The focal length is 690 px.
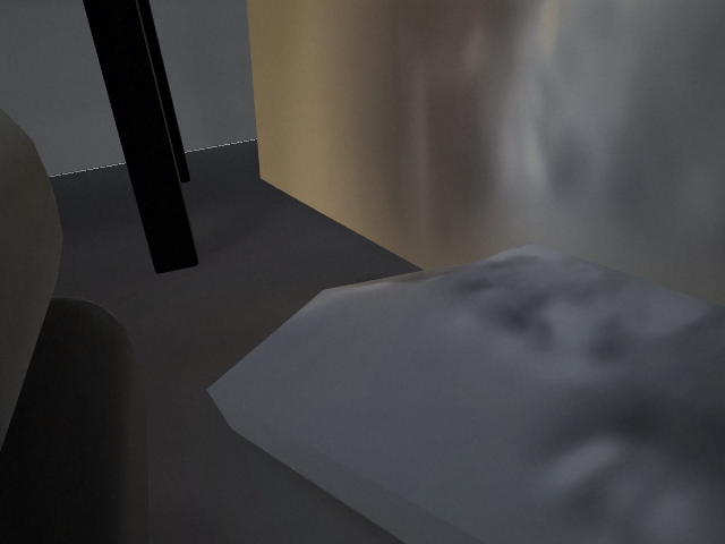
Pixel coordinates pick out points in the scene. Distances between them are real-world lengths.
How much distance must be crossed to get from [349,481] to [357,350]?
0.059 metres

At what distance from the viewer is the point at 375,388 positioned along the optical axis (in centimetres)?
27.5

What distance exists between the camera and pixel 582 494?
0.643 ft

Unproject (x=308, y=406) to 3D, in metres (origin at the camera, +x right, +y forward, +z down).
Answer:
(-0.022, 0.285, 0.056)

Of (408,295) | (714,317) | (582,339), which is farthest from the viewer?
(408,295)

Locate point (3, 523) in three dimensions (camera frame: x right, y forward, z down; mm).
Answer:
(-69, 132, 48)

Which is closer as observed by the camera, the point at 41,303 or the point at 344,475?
the point at 41,303

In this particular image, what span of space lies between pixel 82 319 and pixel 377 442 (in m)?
0.114

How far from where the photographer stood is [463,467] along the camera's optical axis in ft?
0.743

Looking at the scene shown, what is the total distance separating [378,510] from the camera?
0.814ft

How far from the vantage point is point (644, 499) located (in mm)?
186

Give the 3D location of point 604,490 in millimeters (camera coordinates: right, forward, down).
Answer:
(68, 194, 61)

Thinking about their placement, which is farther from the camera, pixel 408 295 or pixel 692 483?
pixel 408 295

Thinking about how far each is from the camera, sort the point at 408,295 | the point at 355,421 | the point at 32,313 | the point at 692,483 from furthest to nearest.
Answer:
the point at 408,295
the point at 355,421
the point at 692,483
the point at 32,313

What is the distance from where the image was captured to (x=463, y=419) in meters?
0.245

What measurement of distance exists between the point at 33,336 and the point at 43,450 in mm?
26

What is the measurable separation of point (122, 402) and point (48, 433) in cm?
4.2

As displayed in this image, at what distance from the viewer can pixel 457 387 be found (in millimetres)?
260

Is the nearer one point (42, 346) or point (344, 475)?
point (42, 346)

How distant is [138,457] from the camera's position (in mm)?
203

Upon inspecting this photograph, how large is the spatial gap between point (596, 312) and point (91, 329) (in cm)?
17.9

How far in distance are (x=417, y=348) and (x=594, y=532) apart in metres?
0.110

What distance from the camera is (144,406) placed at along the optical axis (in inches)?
9.63
